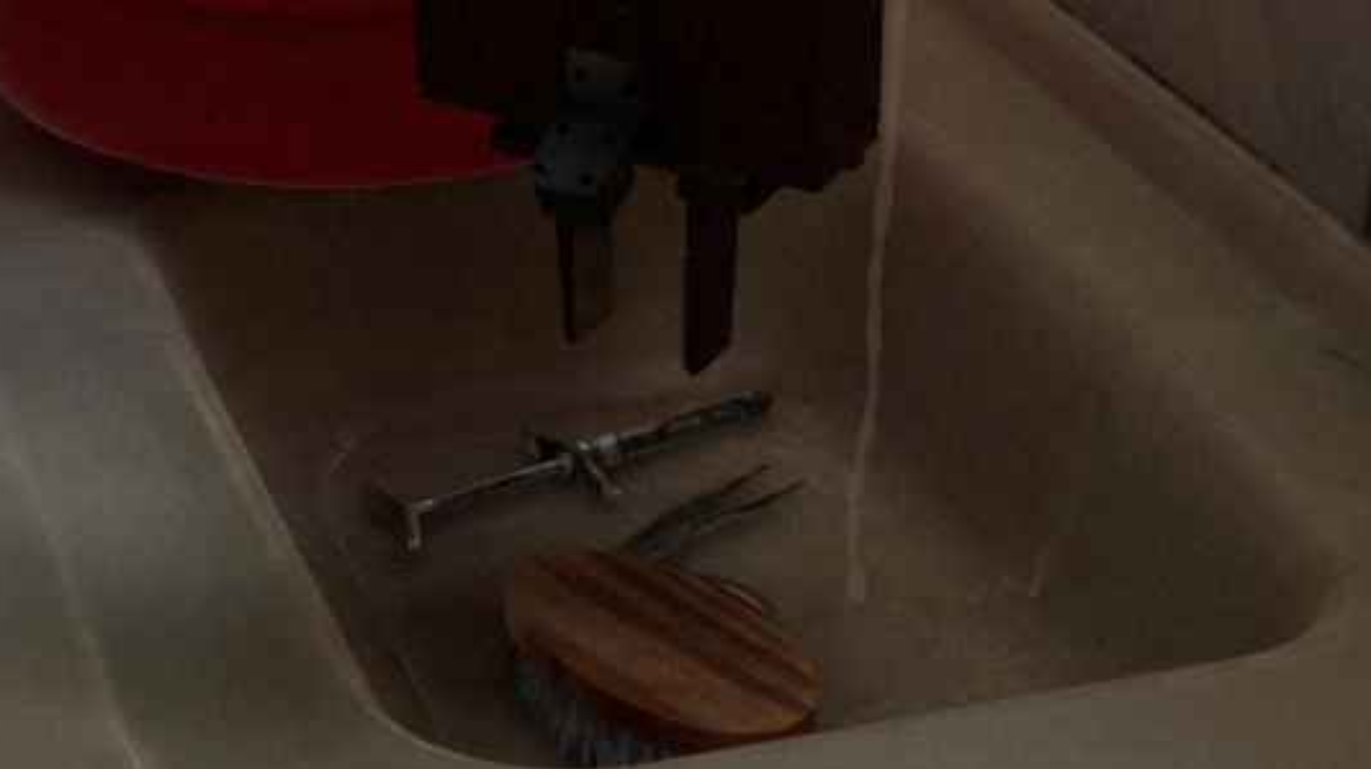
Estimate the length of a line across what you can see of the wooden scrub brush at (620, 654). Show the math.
Actual size ≈ 9.7 cm
Edge pixels: (509, 669), (786, 634)
Apparent size = √((786 - 509)² + (669 - 634)²) = 279 px
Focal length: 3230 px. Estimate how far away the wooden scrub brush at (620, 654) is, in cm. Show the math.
Distance from the camera = focal length · actual size / apparent size = 3230 · 9.7 / 279 = 112.3 cm
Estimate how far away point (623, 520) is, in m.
1.191
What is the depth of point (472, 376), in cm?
126.4
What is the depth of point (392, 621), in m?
1.126
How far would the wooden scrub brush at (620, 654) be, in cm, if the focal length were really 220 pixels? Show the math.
Distance from the camera = focal length · actual size / apparent size = 220 · 9.7 / 279 = 7.6 cm
